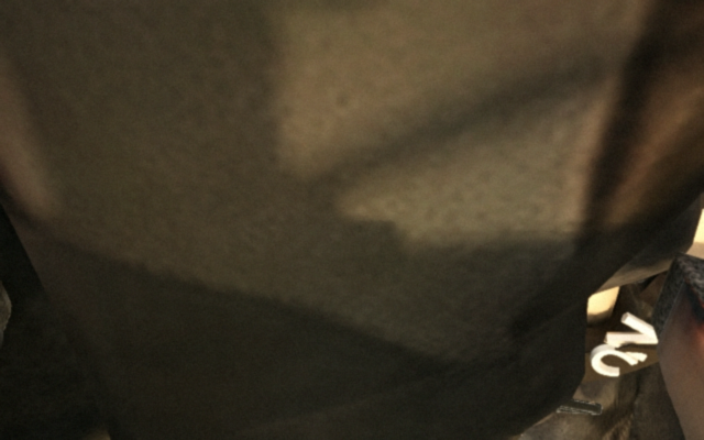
### How far from the camera would you say point (271, 323) is? Round it. Tell me briefly.
It's 10 cm away.

### How far from the camera would you say point (292, 160) is? Round it. Tell me briefly.
It's 8 cm away.

### How far from the camera would you say point (642, 330) is? Round it. Tell me briefly.
It's 27 cm away.

### How far from the camera would you say point (34, 427) is? Round it. Tell me briefly.
It's 20 cm away.

### How far from the camera would you say point (363, 21) is? Round it. Tell me briefly.
It's 6 cm away.

### How far from the camera would you say point (585, 1) is? Round it. Tell me briefly.
It's 6 cm away.

